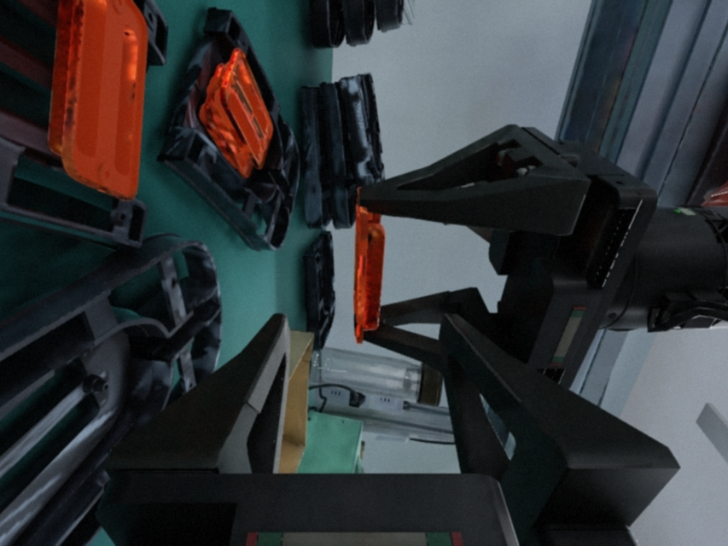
Input: How much distance separates the camera from the spot at pixel column 76, row 386? Round it.
Output: Roughly 6 inches.
Input: dist the clear bottle at column 385, row 383 to the spot at pixel column 713, row 222? Round it.
Output: 19 inches
Input: Which is closer to where the photo was taken from, the clear bottle at column 385, row 383 or the spot at pixel column 11, row 148?
Output: Going with the spot at pixel column 11, row 148.
Input: Is the camera closer to the spot at pixel column 544, row 341 than to the spot at pixel column 262, row 450?
Output: no
Input: What is the distance between the spot at pixel column 187, row 393 and the spot at pixel column 11, row 148, measured point to point? Round it.
Output: About 3 inches, straight-line.
Input: Verify: the spot at pixel column 422, row 345 has smaller depth from the camera than the spot at pixel column 187, row 393.
Output: no
